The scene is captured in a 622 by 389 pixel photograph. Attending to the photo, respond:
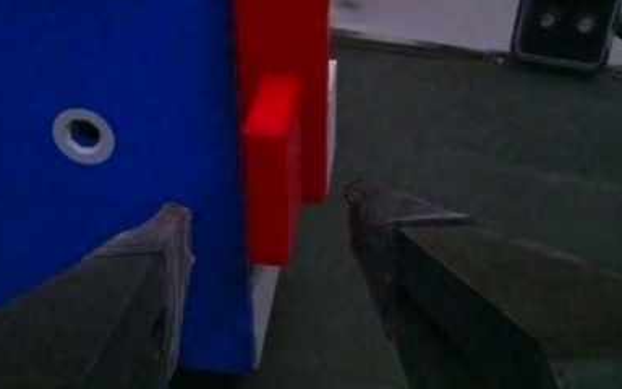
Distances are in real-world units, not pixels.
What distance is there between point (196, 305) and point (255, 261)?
0.187 ft

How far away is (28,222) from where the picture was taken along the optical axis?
19.4 cm

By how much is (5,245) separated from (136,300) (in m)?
0.112

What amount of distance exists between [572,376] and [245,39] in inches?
3.72

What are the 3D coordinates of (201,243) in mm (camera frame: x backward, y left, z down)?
(-191, 27, 12)

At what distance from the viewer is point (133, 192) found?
7.26 inches

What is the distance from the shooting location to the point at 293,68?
0.152m

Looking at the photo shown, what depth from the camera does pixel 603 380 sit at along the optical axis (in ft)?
0.251

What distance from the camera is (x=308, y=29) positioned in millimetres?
147

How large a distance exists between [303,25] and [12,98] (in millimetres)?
73

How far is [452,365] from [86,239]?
107 millimetres

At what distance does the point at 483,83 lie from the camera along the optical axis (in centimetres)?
41.3

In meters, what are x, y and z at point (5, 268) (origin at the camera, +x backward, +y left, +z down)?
(-0.204, 0.082, 0.020)

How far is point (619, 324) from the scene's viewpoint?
0.082 meters

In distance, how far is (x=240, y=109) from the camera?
15.9 centimetres

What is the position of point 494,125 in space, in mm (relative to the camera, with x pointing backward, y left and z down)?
(-376, -86, -33)

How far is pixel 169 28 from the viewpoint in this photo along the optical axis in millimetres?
159
